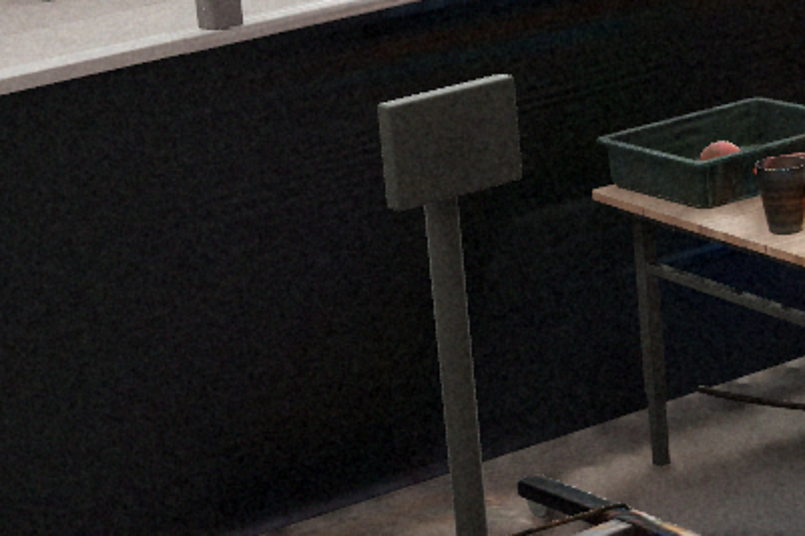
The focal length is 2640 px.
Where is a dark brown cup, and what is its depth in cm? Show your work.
Position in the image: (781, 171)
Edges: (781, 157), (781, 234)
Span in pixels = 234 - 157 = 77 px
Real span ~ 11.5 cm
Depth = focal length * real span / span in pixels = 2640 * 11.5 / 77 = 394.3 cm
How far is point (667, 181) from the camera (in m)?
3.94
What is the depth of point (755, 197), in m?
3.92
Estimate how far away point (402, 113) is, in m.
3.37
